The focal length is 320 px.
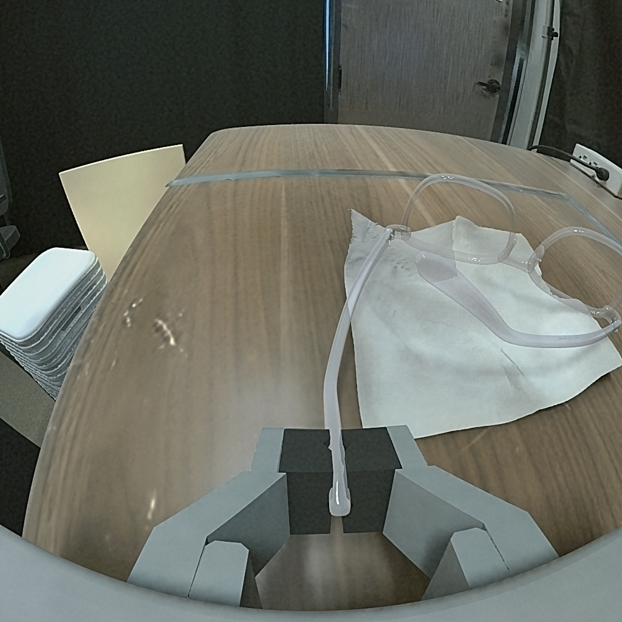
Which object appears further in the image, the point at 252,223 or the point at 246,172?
the point at 246,172

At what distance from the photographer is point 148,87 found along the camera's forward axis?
116.5 centimetres

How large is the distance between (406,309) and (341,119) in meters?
1.64

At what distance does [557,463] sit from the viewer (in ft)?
0.31

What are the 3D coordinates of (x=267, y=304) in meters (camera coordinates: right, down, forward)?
(-0.022, -0.003, 0.158)

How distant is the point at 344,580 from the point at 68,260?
88.7 centimetres

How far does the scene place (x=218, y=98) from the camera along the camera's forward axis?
1.27 metres

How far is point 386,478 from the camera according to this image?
5.0cm

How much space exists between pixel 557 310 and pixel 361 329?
4.73 inches

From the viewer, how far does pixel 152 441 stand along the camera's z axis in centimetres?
10.6

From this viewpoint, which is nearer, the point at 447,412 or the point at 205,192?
the point at 447,412

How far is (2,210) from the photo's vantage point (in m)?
1.03

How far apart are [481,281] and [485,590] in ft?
0.58

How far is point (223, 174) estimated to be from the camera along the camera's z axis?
0.28 m

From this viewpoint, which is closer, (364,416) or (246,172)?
(364,416)

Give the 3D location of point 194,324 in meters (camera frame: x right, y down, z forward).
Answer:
(-0.056, 0.007, 0.148)

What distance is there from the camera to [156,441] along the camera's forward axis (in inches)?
4.18
